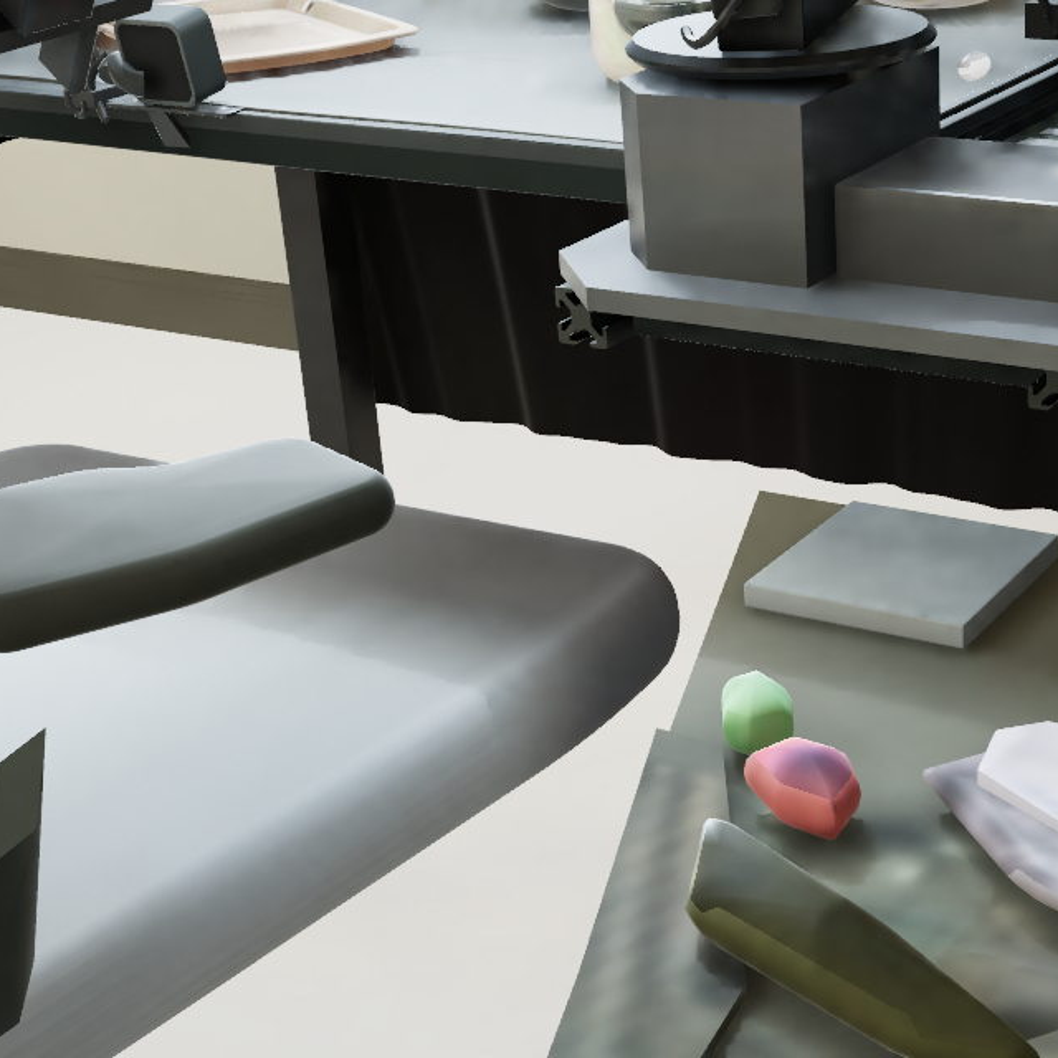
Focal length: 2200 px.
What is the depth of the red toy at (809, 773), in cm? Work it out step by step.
Physical size: about 3.3 cm
Edge pixels: (777, 818), (829, 747)
Apparent size = sqrt((829 - 777)^2 + (818 - 747)^2) = 88 px
Distance = focal length * physical size / apparent size = 2200 * 3.3 / 88 = 82.5 cm
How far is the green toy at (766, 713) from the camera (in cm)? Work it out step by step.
Physical size: about 2.8 cm
Edge pixels: (722, 713), (793, 713)
Apparent size = 793 - 722 = 71 px
Distance = focal length * physical size / apparent size = 2200 * 2.8 / 71 = 86.8 cm
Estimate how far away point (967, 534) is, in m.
1.04
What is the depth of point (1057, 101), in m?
1.05
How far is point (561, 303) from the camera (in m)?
0.75
